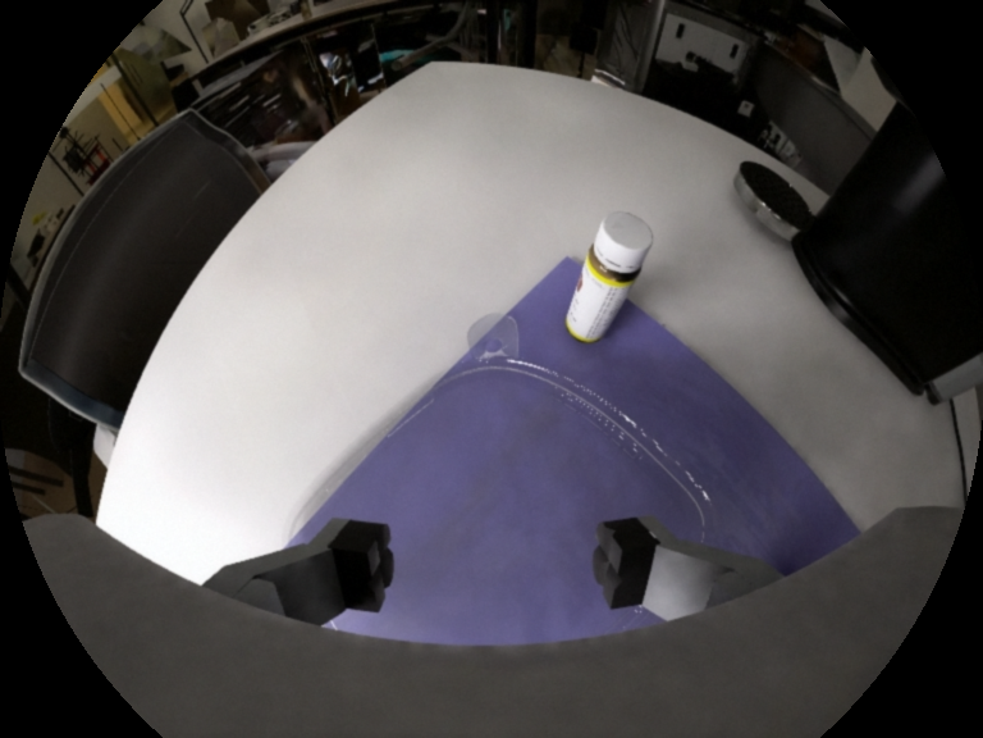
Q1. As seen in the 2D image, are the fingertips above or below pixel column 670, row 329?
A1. Below

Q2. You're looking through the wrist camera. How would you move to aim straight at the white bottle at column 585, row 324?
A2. Right by 1.9 in and up by 2.5 in

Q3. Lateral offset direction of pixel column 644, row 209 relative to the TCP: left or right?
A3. Right

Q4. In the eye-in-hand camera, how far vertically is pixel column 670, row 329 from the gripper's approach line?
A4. Up by 2.6 in

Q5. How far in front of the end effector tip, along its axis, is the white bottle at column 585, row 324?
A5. 3.4 in

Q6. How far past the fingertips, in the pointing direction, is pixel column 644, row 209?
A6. 6.0 in

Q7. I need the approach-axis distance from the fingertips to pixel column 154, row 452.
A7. 3.4 in

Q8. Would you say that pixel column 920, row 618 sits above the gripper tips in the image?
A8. No

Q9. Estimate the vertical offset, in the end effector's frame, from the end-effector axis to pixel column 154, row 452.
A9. Down by 0.8 in

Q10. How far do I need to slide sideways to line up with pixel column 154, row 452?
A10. Left by 10.1 in

